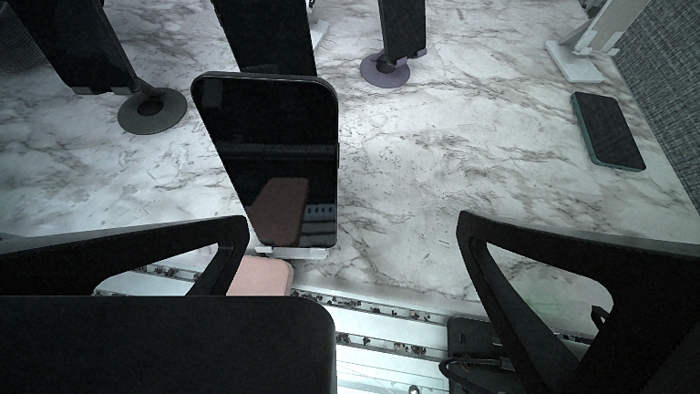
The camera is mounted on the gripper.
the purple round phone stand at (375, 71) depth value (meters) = 0.341
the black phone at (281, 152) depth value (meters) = 0.123
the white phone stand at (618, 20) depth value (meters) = 0.329
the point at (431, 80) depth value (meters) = 0.351
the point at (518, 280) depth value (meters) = 0.229
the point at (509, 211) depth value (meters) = 0.262
